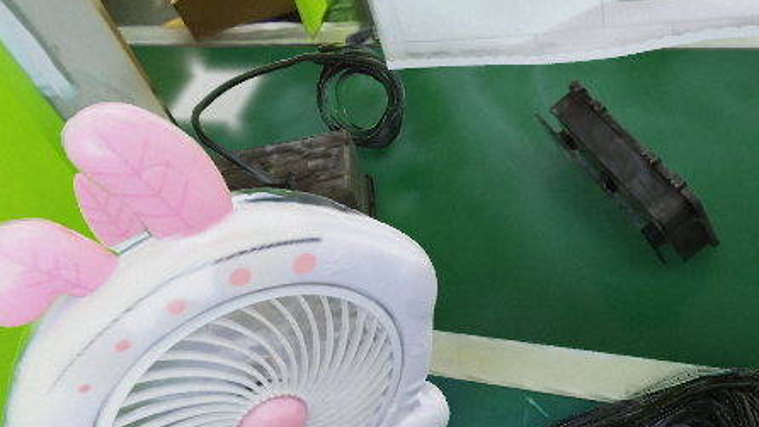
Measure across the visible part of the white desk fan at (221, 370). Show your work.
Real span ≈ 24.0 cm
Endpoints: (8, 383), (430, 359)
Span in pixels = √((430 - 8)² + (383 - 359)²) = 423 px
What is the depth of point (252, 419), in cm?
36.3
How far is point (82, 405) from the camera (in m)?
0.312
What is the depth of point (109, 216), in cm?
30.5
